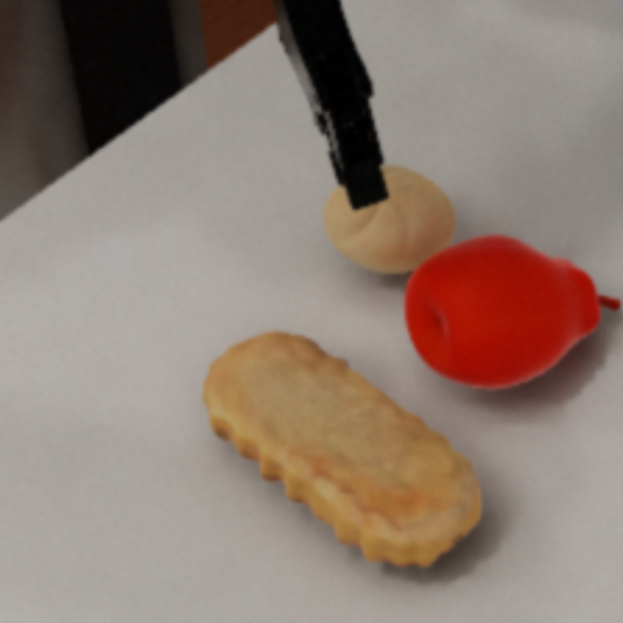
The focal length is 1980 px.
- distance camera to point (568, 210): 103 centimeters
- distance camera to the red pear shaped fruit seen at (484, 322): 89 centimeters
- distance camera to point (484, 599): 86 centimeters
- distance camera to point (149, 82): 148 centimeters
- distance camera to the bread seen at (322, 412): 89 centimeters
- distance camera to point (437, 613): 85 centimeters
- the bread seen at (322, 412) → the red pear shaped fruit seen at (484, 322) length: 8 centimeters
